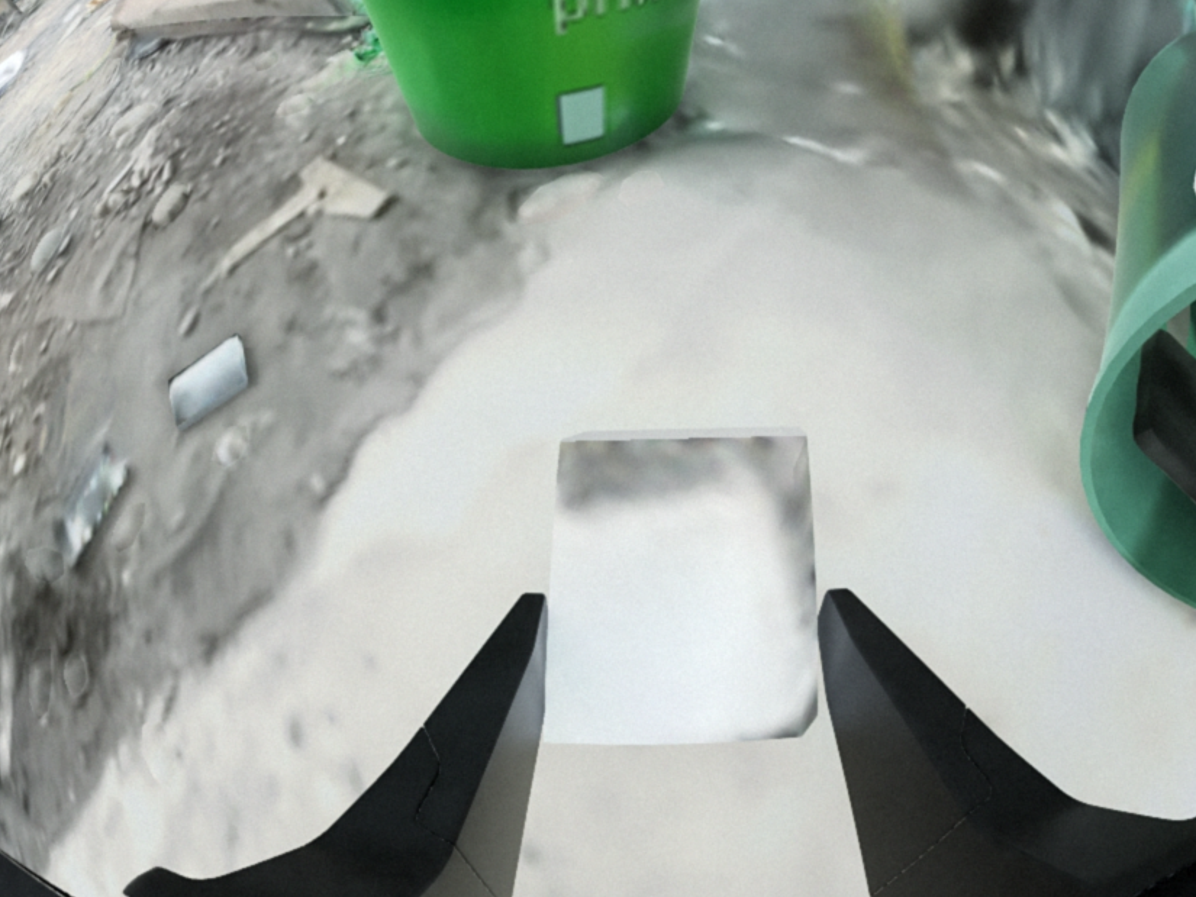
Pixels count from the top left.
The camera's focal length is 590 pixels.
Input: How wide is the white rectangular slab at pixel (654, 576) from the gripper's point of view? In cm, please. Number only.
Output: 4.8
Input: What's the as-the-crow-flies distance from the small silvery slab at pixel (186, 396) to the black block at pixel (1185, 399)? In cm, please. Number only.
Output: 44.4
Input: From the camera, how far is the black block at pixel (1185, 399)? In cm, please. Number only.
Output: 15.8
